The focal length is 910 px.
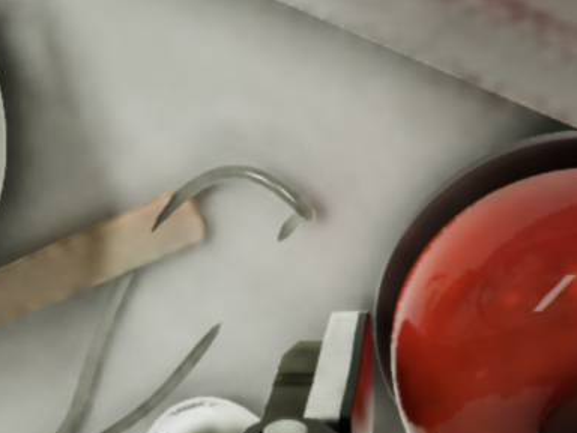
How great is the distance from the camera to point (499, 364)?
12.8 centimetres

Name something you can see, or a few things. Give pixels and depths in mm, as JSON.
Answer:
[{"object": "wooden spoon", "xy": [62, 260], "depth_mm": 162}]

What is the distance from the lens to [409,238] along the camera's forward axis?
0.15 metres

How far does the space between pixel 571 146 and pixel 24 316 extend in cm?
10.3

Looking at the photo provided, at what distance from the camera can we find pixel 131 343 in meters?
0.17

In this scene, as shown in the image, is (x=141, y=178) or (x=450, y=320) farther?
(x=141, y=178)

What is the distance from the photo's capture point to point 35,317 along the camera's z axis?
6.80 inches

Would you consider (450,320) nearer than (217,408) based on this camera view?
Yes

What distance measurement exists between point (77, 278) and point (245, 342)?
3.2cm

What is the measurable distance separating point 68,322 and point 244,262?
0.116ft

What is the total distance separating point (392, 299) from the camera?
155mm

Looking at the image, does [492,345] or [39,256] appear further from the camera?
[39,256]

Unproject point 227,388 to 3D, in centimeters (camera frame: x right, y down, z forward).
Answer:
(-1.1, 3.3, 17.5)

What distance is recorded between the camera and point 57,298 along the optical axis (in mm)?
166

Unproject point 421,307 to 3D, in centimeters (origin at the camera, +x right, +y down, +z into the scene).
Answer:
(2.0, 1.4, 13.8)

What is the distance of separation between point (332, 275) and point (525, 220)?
43 mm

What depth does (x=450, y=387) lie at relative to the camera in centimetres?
13.3

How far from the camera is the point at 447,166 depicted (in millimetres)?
152
